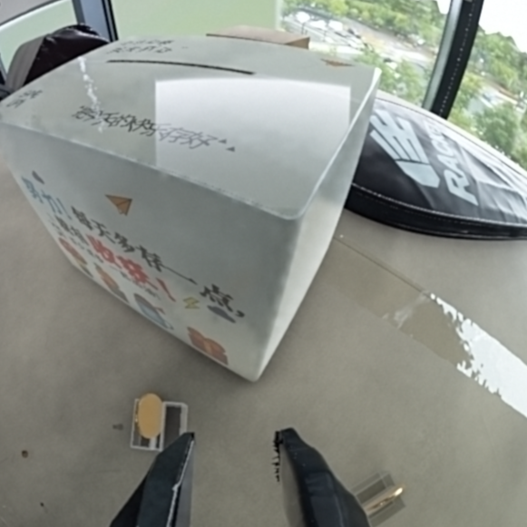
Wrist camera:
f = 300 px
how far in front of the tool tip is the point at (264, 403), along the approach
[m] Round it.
0.07 m
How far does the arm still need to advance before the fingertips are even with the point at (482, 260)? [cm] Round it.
13 cm
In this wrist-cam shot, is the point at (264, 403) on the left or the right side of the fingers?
right
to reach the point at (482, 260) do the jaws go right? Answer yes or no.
yes
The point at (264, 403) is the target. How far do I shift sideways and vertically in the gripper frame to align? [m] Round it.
right 0.02 m, down 0.04 m
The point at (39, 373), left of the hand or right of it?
left
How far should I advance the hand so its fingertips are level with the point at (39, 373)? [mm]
77 mm
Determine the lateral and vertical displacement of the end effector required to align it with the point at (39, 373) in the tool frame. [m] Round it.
left 0.13 m, down 0.04 m
